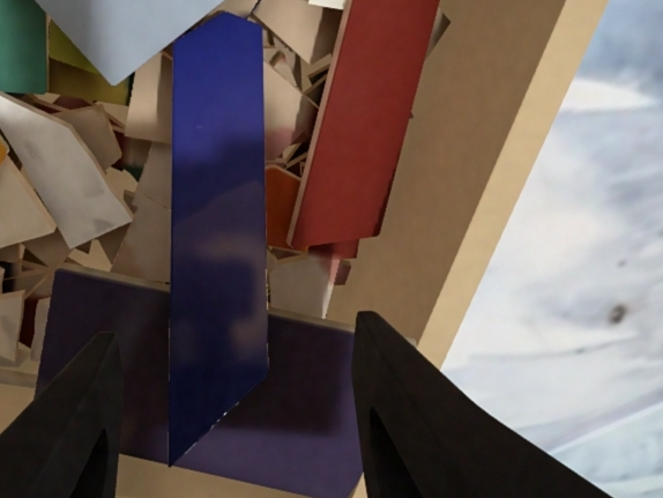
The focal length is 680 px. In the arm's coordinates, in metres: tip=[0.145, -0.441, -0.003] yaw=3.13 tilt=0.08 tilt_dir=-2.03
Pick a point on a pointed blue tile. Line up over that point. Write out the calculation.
Pointed blue tile: at (201, 331)
Spot straight below the gripper: (227, 198)
Gap right in the image ≈ -0.007 m
Gap up in the image ≈ -0.025 m
Image right, in the arm's axes = (cos(yaw), sin(yaw)) = (cos(3.13), sin(3.13)) = (-1.000, 0.012)
Image up, in the arm's axes = (-sin(yaw), cos(yaw)) = (-0.012, -1.000)
Move = gap right × image right + gap up × image up = -0.007 × (-1.000, 0.012) + (-0.025) × (-0.012, -1.000) = (0.007, 0.025) m
Target = tip + move = (0.145, -0.441) + (0.007, 0.025) = (0.152, -0.416) m
Distance to move = √(0.007² + 0.025²) = 0.026 m
Lined up to begin with (within 0.02 m)? 0.026 ≥ 0.02, so no
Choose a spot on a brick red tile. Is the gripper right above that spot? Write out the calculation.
Brick red tile: at (381, 16)
Spot straight below the gripper: (227, 198)
Gap right in the image ≈ 0.042 m
Gap up in the image ≈ 0.034 m
Image right, in the arm's axes = (cos(yaw), sin(yaw)) = (cos(3.13), sin(3.13)) = (-1.000, 0.012)
Image up, in the arm's axes = (-sin(yaw), cos(yaw)) = (-0.012, -1.000)
Move = gap right × image right + gap up × image up = 0.042 × (-1.000, 0.012) + 0.034 × (-0.012, -1.000) = (-0.042, -0.033) m
Target = tip + move = (0.145, -0.441) + (-0.042, -0.033) = (0.103, -0.474) m
Distance to move = √((-0.042)² + (-0.033)²) = 0.053 m
Lined up (within 0.02 m)? 0.053 ≥ 0.02, so no
